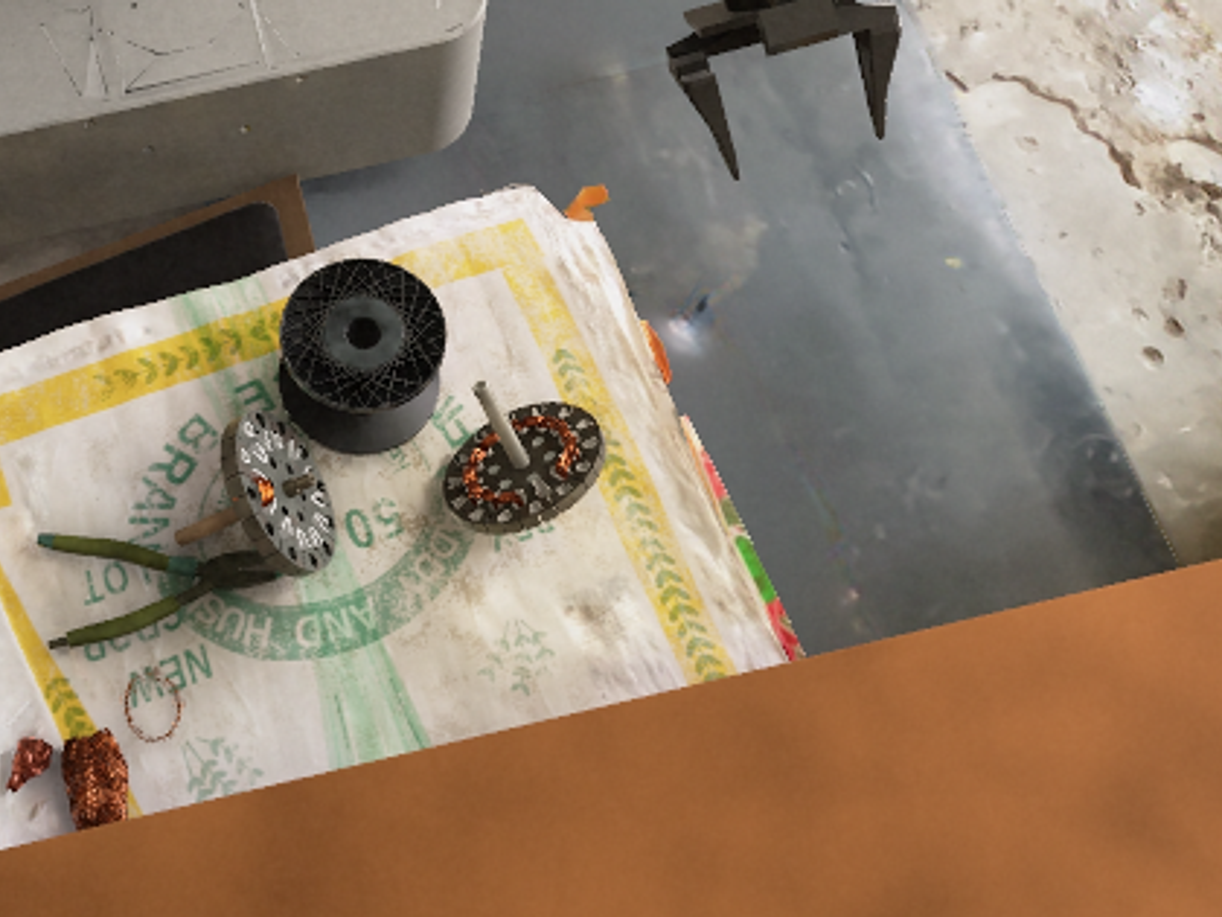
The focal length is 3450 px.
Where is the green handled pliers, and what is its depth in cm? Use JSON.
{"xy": [213, 577], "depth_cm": 250.4}
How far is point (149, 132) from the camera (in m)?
2.76
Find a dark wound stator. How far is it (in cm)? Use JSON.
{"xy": [490, 481], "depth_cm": 250.4}
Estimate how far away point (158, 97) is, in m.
2.71
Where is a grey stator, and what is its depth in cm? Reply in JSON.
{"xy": [283, 522], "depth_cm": 244.5}
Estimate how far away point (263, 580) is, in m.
2.51
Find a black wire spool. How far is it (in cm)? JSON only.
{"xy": [379, 394], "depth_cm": 248.6}
